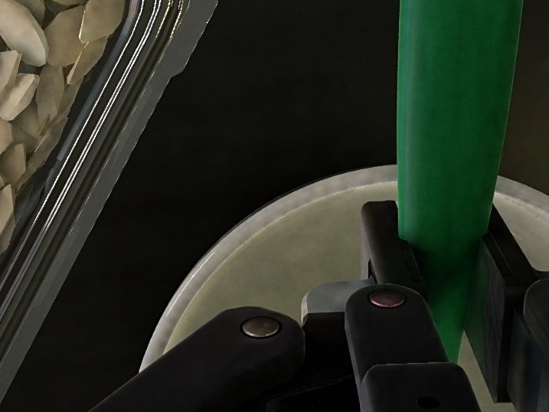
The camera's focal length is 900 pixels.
Which of these is closer to the viewer: point 283,319 or point 485,325? Answer in a sentence. Of point 485,325 and point 283,319, the one nearer the lens is point 283,319.
State how much farther from the camera point 55,117 is than point 424,264. I need it in centimetres. Answer in a sentence. Measured from the camera, point 55,117 sits behind point 424,264 by 5.5 cm.
How much distance separates the camera from point 508,267 (centimetres)? Answer in a sentence. Measured from the camera, point 508,267 is 14.0 cm away.
If I'm looking through this camera, how far away is point 516,344 (centimetres)? Answer in a sentence. From the viewpoint of this photo, point 516,344 is 13.5 cm away.
Find the distance between point 340,287 and the camera. I need it in centimetres. Answer in a sentence. Point 340,287 appears at a camera distance of 14.3 cm.
